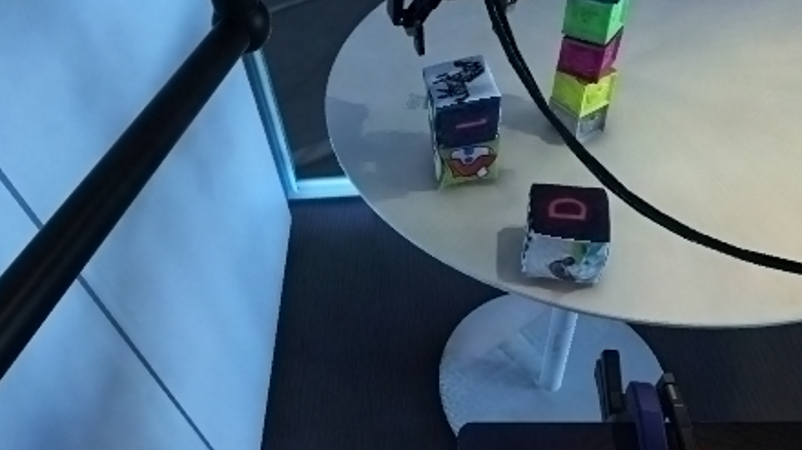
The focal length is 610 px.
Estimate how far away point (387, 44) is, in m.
1.093
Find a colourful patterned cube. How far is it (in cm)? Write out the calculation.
Pixel: (452, 170)
Endpoints: (434, 159), (497, 159)
Size in pixels = 497 - 434 = 63 px
Real size ~ 8.0 cm
Distance = focal length * real size / size in pixels = 610 * 8.0 / 63 = 77.5 cm
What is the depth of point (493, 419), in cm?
165.4
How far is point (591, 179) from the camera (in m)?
0.801
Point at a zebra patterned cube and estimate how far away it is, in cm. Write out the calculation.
Pixel: (472, 121)
Endpoints: (446, 62), (462, 146)
Size in pixels = sqrt((462 - 446)**2 + (146 - 62)**2) = 86 px
Real size ~ 10.5 cm
Distance = focal length * real size / size in pixels = 610 * 10.5 / 86 = 74.5 cm
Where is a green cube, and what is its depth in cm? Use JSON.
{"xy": [584, 20], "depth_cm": 73.2}
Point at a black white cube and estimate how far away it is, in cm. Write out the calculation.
Pixel: (565, 237)
Endpoints: (562, 280), (572, 185)
Size in pixels = sqrt((572 - 562)**2 + (280 - 185)**2) = 96 px
Real size ~ 10.6 cm
Distance = focal length * real size / size in pixels = 610 * 10.6 / 96 = 67.4 cm
